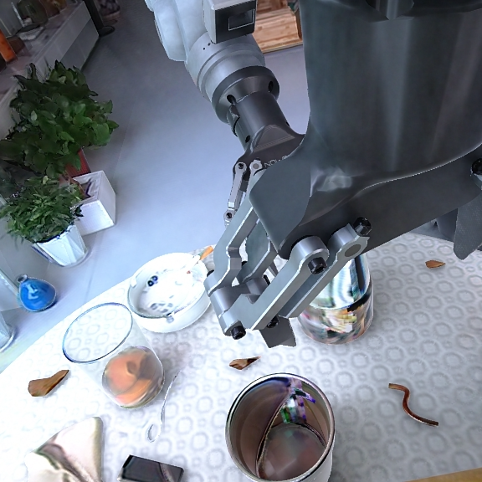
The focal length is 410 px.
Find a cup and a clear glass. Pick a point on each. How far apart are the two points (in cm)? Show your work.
Cup: at (289, 442), depth ≈ 32.0 cm
Clear glass: at (129, 372), depth ≈ 33.4 cm
Difference across the image ≈ 13.9 cm
Depth difference = 33.4 − 32.0 = 1.4 cm
Total distance = √(difference across the image² + depth difference²) = √(13.9² + 1.4²) = 14.0 cm
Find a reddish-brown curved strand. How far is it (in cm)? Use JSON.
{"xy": [436, 424], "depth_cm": 31.2}
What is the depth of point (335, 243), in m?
0.12
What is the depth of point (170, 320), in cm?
41.1
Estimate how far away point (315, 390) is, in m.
0.28
